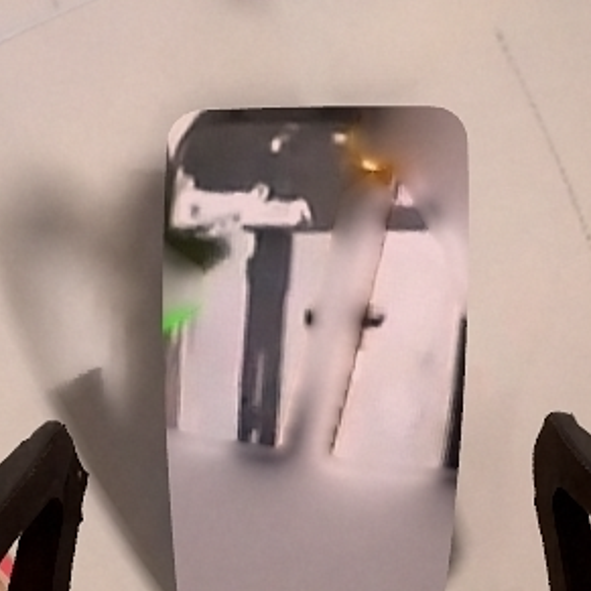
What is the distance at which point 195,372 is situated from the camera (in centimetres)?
13.4

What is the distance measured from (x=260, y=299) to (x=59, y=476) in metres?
0.061

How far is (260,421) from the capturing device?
135 mm

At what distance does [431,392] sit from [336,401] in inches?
0.91

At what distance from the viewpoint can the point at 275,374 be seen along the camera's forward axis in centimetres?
13.4

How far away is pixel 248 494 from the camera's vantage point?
139mm

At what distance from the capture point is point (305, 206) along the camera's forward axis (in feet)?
0.418

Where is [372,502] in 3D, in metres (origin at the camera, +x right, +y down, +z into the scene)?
(0.019, 0.054, 0.138)

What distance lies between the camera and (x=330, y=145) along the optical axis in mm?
125

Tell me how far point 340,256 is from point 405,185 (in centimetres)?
2.2

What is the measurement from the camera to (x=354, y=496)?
138 millimetres

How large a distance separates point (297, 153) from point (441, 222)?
37mm

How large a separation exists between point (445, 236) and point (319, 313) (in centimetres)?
3.4

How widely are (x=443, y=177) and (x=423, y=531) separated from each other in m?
0.091

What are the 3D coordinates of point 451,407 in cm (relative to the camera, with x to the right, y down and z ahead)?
(3.8, 2.8, 13.4)

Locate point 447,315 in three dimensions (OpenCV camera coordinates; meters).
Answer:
(0.036, 0.005, 0.130)

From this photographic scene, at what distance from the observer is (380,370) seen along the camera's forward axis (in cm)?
13.3

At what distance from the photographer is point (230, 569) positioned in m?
0.142
